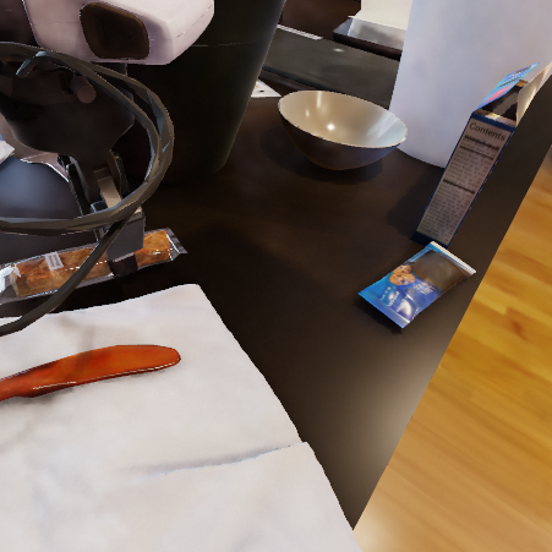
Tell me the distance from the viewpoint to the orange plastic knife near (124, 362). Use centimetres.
I'd estimate 28.5 cm.
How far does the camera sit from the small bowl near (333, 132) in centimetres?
Approximately 63.3 cm.
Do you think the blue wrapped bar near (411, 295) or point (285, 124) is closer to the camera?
the blue wrapped bar near (411, 295)
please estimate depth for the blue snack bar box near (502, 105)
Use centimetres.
Its depth is about 46.0 cm.
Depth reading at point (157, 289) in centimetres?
That's 36.9 cm.
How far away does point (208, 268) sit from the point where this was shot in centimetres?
Estimated at 40.0 cm.
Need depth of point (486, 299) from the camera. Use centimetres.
Its depth is about 169.1 cm.
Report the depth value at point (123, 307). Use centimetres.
Maybe 32.7 cm.
